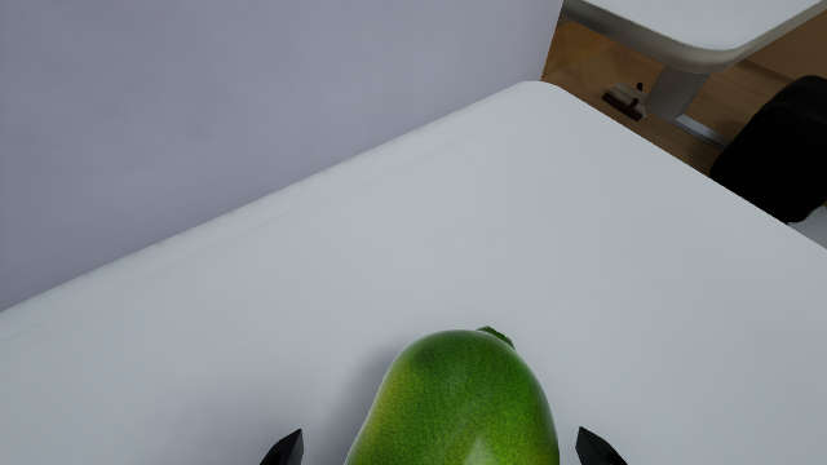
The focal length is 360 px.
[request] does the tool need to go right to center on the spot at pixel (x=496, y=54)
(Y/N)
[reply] Y
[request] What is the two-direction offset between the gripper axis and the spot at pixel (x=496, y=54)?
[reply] Move 5.4 cm to the right and 14.4 cm up.
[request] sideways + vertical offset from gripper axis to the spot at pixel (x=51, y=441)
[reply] In the gripper frame, pointing the fingers straight at the spot at pixel (x=51, y=441) calls for a shift of 16.5 cm to the left and 2.9 cm down.
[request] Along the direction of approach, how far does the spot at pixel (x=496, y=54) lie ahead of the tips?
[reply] 21.1 cm more.
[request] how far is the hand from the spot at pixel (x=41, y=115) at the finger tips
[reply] Looks like 19.9 cm.
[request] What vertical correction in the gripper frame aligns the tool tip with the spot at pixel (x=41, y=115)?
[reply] The gripper's vertical error to the spot at pixel (x=41, y=115), expressed in its own frame, is 10.3 cm up.
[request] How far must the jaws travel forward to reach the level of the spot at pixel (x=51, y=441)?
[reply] 2.3 cm from the fingertips.
